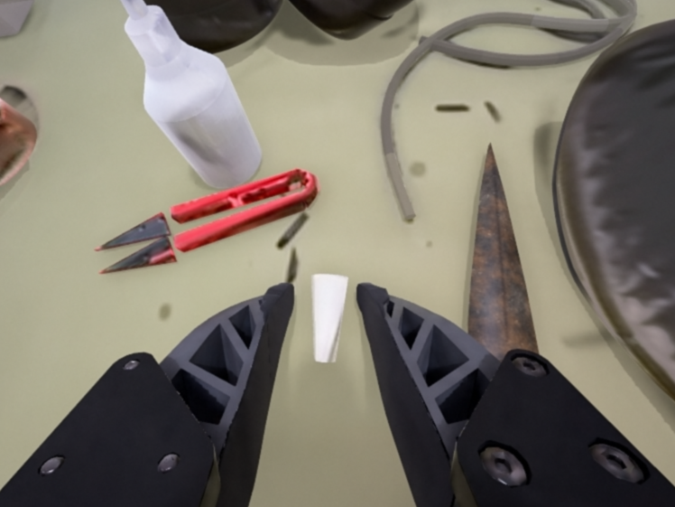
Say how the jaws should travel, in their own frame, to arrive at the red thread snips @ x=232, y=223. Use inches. Left: 2 in, up: 1 in, forward: 1 in.
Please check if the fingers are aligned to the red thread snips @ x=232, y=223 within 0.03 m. Nope.
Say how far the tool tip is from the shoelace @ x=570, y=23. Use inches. Around 8 in.
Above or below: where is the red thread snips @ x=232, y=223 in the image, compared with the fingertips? Above.
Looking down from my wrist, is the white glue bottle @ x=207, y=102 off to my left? Yep.
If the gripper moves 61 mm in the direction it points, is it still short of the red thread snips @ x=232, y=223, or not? Nope.
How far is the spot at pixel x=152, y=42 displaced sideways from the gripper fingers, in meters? Left: 0.05 m.
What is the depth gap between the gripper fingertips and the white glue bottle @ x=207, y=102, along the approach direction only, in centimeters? Around 2 cm.
